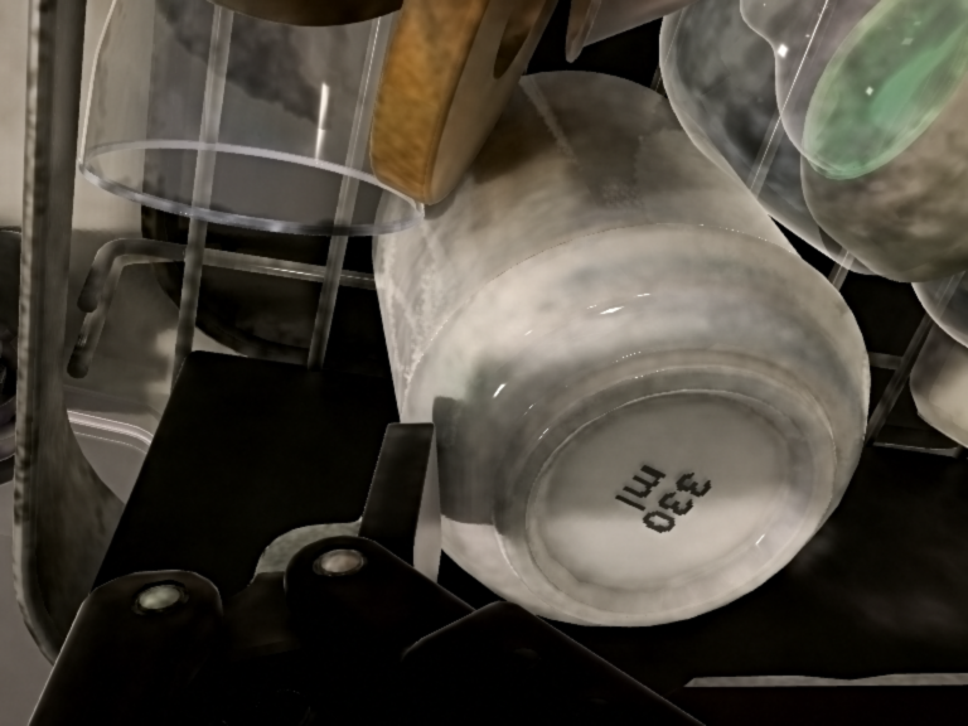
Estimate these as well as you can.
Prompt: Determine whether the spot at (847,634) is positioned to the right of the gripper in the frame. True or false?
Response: True.

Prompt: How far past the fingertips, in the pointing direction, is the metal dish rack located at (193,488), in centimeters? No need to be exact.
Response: Roughly 2 centimeters.

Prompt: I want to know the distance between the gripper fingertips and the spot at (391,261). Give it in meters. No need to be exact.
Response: Roughly 0.07 meters.

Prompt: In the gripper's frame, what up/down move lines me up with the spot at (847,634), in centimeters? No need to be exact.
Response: Down by 6 centimeters.

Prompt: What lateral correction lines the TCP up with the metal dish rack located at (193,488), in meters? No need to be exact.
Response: Left by 0.09 meters.

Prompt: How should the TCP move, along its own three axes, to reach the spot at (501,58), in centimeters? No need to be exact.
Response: Left by 3 centimeters, up by 6 centimeters, forward by 3 centimeters.

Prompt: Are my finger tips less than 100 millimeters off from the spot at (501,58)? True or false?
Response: True.

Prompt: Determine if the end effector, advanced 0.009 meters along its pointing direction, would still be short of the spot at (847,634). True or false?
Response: True.

